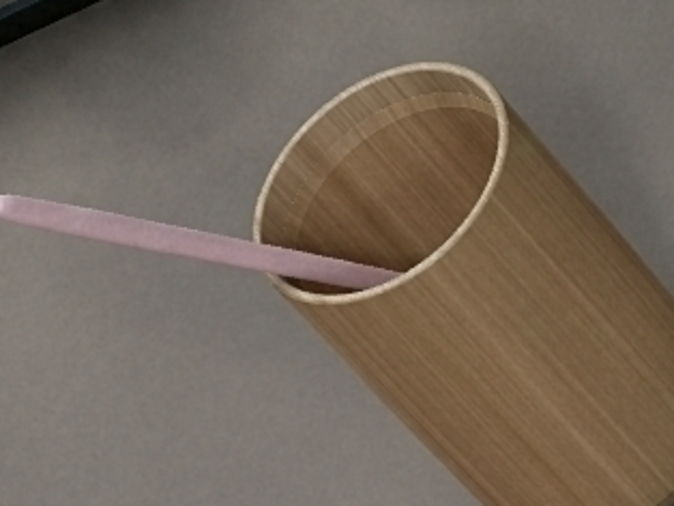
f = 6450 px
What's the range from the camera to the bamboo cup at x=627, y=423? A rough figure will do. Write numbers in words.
one hundred seventy-seven centimetres
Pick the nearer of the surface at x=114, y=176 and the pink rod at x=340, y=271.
the pink rod at x=340, y=271
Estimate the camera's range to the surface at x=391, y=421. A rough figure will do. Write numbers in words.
one hundred eighty-seven centimetres
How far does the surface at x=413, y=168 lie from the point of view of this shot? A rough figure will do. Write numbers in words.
one hundred seventy-nine centimetres
